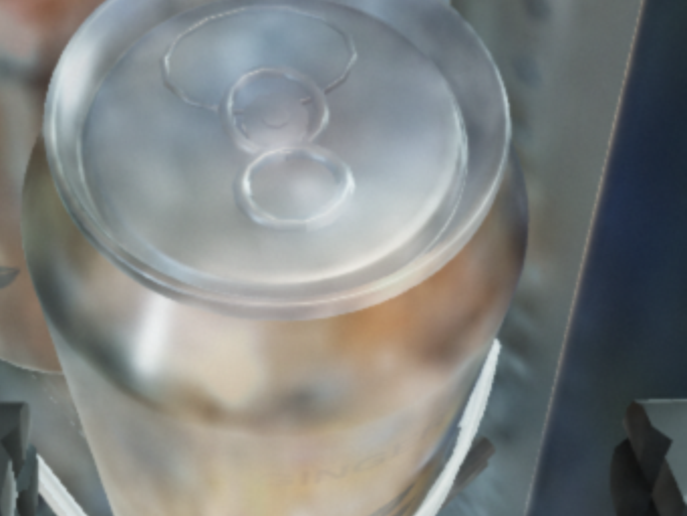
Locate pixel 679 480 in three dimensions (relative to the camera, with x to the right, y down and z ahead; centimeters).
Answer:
(3.6, 2.4, 12.0)

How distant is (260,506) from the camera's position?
144 millimetres

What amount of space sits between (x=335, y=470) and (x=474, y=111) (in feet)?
0.157

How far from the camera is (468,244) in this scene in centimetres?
11.9

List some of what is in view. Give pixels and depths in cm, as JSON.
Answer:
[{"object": "orange can", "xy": [315, 361], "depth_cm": 11.5}]

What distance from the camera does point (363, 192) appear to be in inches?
4.76

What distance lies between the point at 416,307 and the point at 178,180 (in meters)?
0.030

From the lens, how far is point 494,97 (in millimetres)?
125

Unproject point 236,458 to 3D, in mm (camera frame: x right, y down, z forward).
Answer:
(-13, 24, 128)

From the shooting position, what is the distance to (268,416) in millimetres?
119

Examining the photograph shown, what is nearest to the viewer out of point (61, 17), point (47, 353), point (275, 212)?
point (275, 212)

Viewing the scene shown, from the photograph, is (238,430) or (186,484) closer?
(238,430)

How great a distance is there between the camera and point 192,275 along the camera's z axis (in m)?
0.115

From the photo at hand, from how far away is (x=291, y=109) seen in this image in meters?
0.125

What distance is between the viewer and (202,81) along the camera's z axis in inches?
5.03

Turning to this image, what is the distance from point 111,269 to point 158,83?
2.6cm

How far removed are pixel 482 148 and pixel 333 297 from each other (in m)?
0.030

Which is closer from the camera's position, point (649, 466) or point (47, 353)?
point (649, 466)
